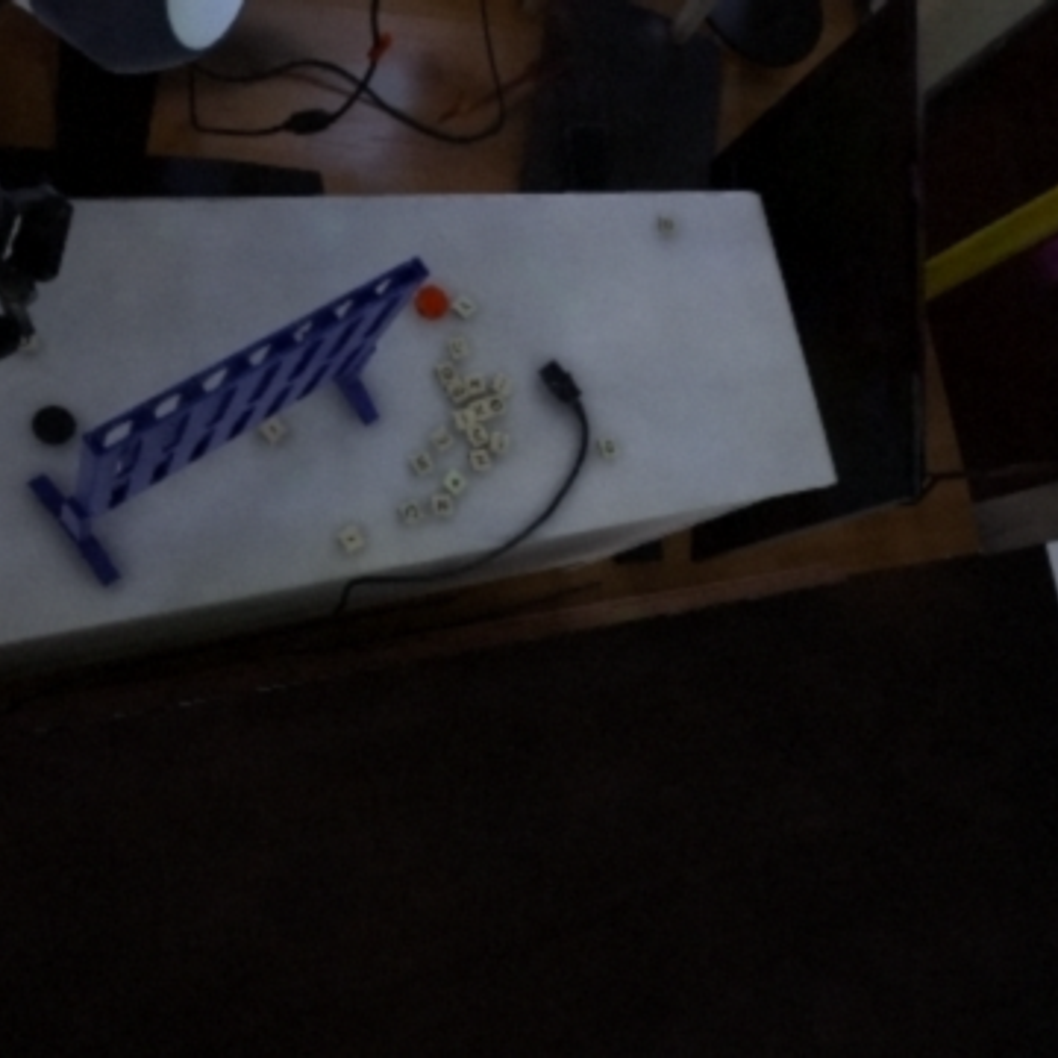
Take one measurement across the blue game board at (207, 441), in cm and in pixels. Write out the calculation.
True size ≈ 28.3 cm
Edges: (62, 531), (381, 334)
Apparent size = √((381 - 62)² + (531 - 334)²) = 375 px
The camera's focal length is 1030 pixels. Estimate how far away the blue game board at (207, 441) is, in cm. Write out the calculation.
Distance = focal length × true size / apparent size = 1030 × 28.3 / 375 = 77.7 cm
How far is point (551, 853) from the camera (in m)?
1.604
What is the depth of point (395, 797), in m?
1.513
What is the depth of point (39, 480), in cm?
81.1
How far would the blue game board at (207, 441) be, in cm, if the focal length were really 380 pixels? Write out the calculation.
Distance = focal length × true size / apparent size = 380 × 28.3 / 375 = 28.7 cm
